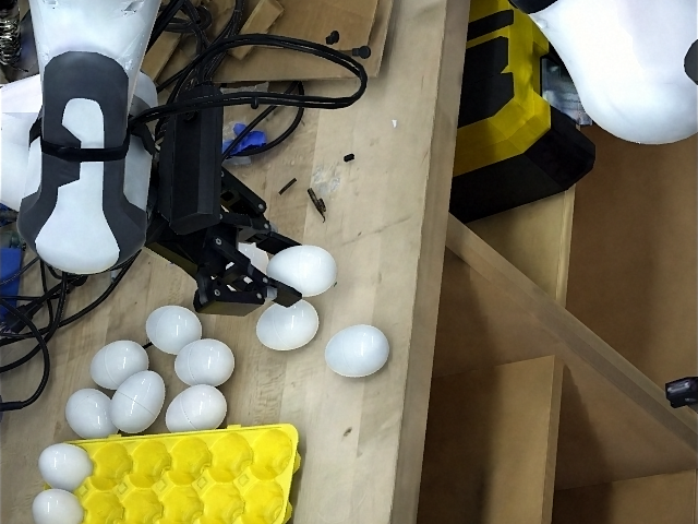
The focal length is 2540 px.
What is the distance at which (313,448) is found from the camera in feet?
7.406

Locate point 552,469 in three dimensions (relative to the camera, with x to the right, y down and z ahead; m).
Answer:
(0.200, 0.205, 2.505)

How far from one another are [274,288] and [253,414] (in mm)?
158

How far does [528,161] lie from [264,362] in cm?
40.5

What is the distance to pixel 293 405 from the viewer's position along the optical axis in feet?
7.528

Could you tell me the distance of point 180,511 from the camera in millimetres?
2303

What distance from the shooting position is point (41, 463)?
2.353 metres

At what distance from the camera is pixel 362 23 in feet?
7.924

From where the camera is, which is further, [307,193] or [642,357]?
[642,357]

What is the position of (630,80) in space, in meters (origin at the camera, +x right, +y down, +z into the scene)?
(0.189, -0.122, 1.702)

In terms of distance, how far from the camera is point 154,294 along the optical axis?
2470 mm

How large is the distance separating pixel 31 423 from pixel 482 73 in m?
0.568

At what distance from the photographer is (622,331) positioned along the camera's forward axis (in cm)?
314.3

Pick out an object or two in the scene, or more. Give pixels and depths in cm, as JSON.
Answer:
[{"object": "white egg", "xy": [302, 272], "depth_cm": 221.9}]

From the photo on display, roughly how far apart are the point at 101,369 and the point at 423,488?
1.231 ft

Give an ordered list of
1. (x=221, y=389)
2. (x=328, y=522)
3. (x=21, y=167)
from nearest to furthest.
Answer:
(x=21, y=167) → (x=328, y=522) → (x=221, y=389)

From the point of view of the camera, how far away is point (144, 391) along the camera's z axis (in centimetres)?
236.3

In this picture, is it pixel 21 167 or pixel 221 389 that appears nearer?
pixel 21 167
